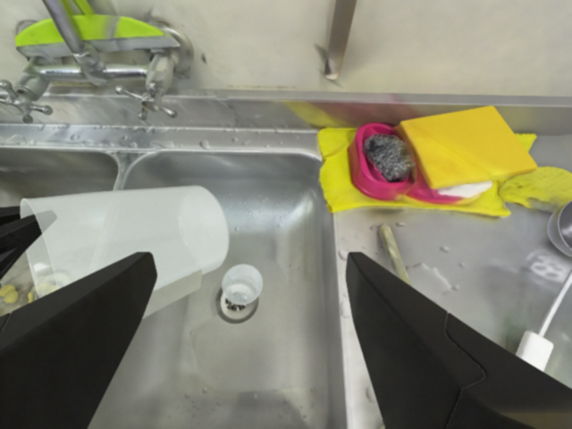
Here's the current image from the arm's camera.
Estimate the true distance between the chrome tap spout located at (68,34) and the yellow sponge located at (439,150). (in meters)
0.469 m.
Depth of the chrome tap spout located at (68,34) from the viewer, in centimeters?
30.1 cm.
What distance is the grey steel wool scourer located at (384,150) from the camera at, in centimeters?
39.6 cm.
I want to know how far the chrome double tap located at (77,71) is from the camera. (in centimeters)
34.2 cm.
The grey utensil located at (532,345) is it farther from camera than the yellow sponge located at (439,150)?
No.
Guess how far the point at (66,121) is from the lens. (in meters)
0.461 m.
